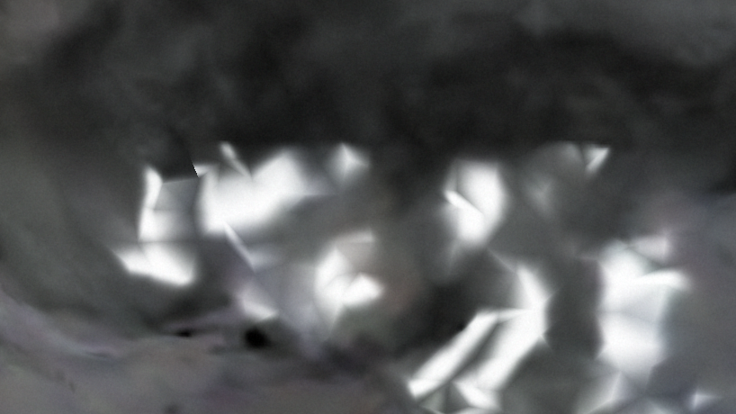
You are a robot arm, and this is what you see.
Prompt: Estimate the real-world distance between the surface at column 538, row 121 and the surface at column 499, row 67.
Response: roughly 0.9 centimeters

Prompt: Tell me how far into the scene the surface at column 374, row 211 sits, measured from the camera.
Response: roughly 14.4 centimeters

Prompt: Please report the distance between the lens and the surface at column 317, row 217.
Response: roughly 14.3 centimeters

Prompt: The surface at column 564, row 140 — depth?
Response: roughly 14.1 centimeters

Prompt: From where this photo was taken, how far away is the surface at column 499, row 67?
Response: roughly 13.8 centimeters

